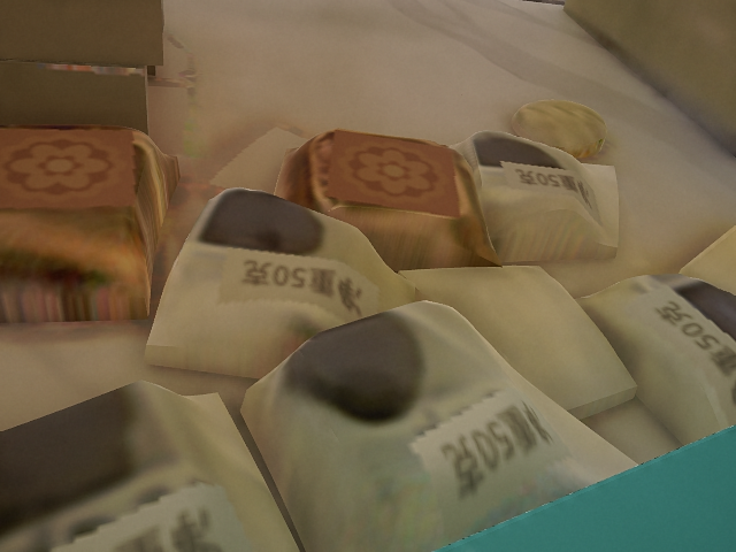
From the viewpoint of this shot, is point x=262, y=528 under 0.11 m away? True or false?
false
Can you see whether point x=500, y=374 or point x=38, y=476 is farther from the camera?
Point x=500, y=374.
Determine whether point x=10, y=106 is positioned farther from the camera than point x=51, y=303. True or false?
true
